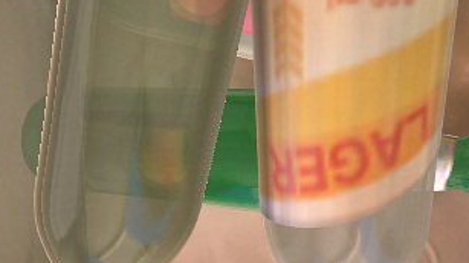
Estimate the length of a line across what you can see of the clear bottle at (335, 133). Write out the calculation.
Physical size ≈ 6.5 cm
Endpoints: (256, 133), (441, 133)
Size in pixels = 441 - 256 = 185 px
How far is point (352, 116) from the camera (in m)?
0.131
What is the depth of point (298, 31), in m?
0.127
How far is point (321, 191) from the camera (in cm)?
14.3
